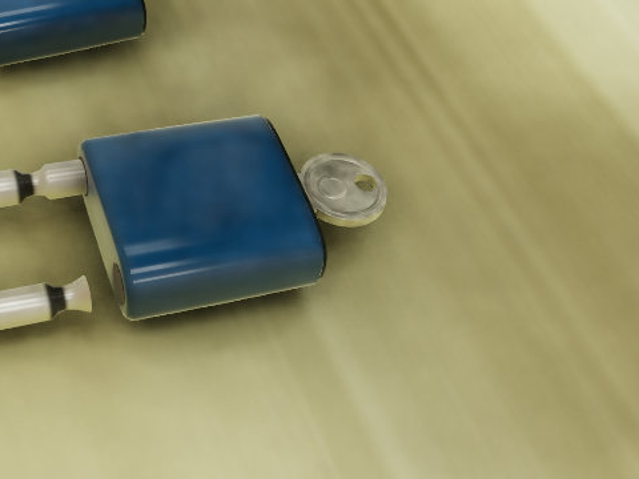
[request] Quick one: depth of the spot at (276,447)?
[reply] Roughly 171mm.
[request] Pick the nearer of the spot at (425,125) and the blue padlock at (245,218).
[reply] The blue padlock at (245,218), by the look of it.
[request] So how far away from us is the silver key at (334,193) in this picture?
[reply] Approximately 196mm.
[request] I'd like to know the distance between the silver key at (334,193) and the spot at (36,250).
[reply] Somewhere around 52mm.
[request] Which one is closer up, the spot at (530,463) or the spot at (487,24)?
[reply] The spot at (530,463) is nearer.
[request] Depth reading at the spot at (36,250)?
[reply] Approximately 186mm.
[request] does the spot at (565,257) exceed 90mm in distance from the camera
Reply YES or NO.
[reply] YES
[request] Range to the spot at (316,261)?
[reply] That's 182mm.
